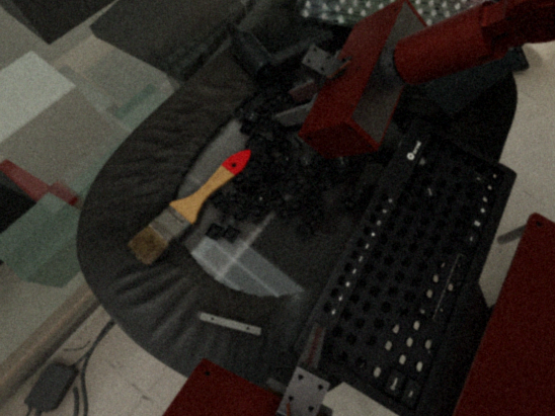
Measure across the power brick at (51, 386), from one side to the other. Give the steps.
True size ≈ 5.9 cm
Edges: (39, 378), (65, 395)
Size in pixels = √((65 - 39)² + (395 - 378)²) = 31 px
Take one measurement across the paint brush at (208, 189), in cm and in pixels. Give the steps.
True size ≈ 17.7 cm
Edges: (138, 254), (250, 151)
Size in pixels = √((250 - 138)² + (254 - 151)²) = 152 px
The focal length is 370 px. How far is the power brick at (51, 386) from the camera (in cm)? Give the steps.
Depth = focal length · true size / size in pixels = 370 · 5.9 / 31 = 70.4 cm
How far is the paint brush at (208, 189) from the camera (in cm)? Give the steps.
Depth = focal length · true size / size in pixels = 370 · 17.7 / 152 = 43.1 cm
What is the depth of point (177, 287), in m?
0.420
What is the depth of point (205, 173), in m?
0.480
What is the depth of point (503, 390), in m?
0.576
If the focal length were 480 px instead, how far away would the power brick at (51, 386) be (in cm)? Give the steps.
Depth = focal length · true size / size in pixels = 480 · 5.9 / 31 = 91.4 cm
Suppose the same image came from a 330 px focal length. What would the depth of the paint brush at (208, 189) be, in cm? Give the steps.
Depth = focal length · true size / size in pixels = 330 · 17.7 / 152 = 38.4 cm
